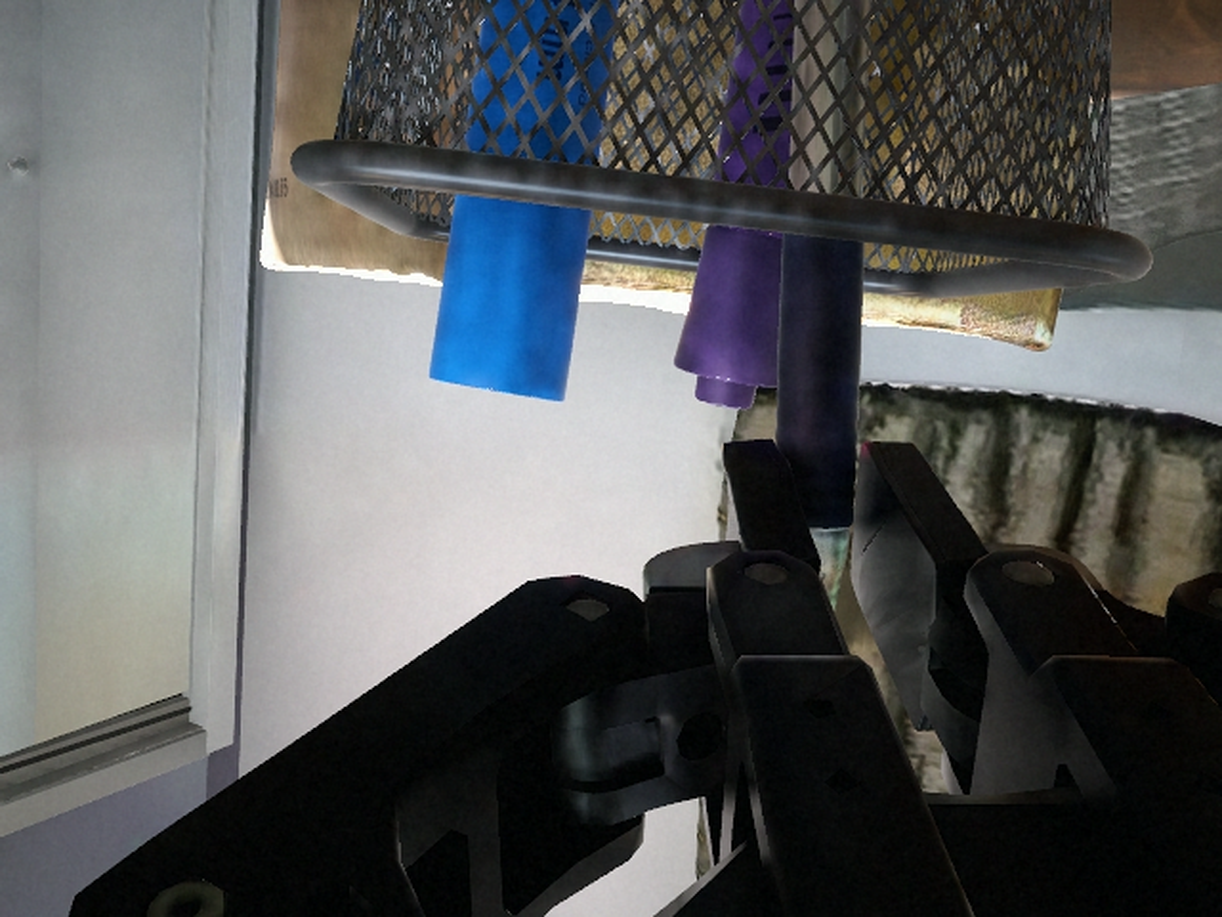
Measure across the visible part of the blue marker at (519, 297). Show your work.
Actual size ≈ 1.8 cm
Edge pixels: (443, 286), (578, 306)
Apparent size = √((578 − 443)² + (306 − 286)²) = 136 px
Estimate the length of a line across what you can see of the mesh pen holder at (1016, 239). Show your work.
Actual size ≈ 9.5 cm
Edge pixels: (296, 149), (1110, 149)
Apparent size = 1110 − 296 = 814 px
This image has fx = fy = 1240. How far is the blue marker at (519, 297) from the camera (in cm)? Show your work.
Depth = focal length × actual size ÷ apparent size = 1240 × 1.8 ÷ 136 = 16.4 cm
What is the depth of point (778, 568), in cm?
12.5
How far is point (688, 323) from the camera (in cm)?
19.0
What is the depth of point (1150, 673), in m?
0.10
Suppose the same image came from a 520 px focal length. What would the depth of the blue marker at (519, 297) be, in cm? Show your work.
Depth = focal length × actual size ÷ apparent size = 520 × 1.8 ÷ 136 = 6.9 cm
